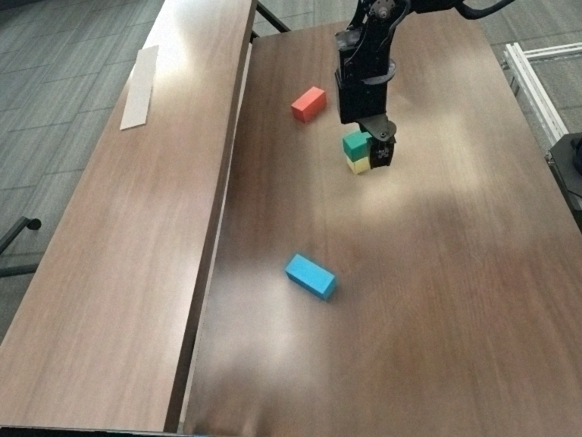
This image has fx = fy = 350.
[request] Calculate the distance from the red block near (x=310, y=109) to the blue block near (x=314, y=283). I need it in cm. Number only.
[reply] 33.0
[request] How far from the camera would you say the red block near (x=310, y=109) is in cm? Number only.
[reply] 61.1
[request] How far from the camera would you say the blue block near (x=314, y=283) is in cm? Number only.
[reply] 42.3
[request] Which is closer to where the photo was taken from, pixel (x=422, y=284) or pixel (x=320, y=92)?
[reply] pixel (x=422, y=284)
[request] Depth to pixel (x=483, y=26), please. I need it in cm. Number only.
[reply] 180.6
[request] From the camera's point of view, which is nearer: pixel (x=214, y=315) or pixel (x=414, y=64)?
[reply] pixel (x=214, y=315)
